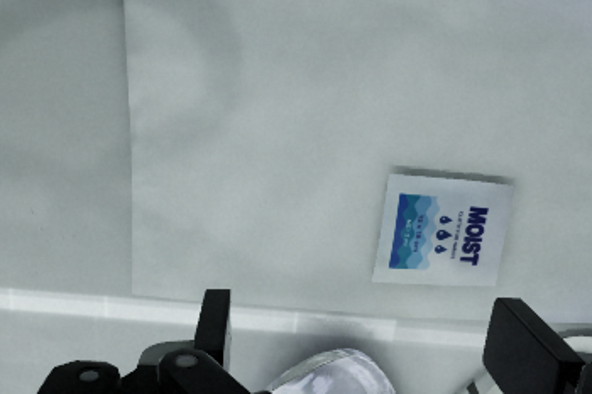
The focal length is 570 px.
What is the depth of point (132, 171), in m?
0.264
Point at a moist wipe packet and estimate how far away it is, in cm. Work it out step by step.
Position in the image: (438, 215)
Edges: (380, 227), (503, 239)
Size in the image = sqrt((503 - 380)^2 + (239 - 227)^2) = 124 px
Actual size ≈ 5.8 cm
Distance from the camera = focal length * actual size / size in the image = 570 * 5.8 / 124 = 26.7 cm
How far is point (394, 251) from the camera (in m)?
0.271
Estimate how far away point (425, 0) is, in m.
0.227
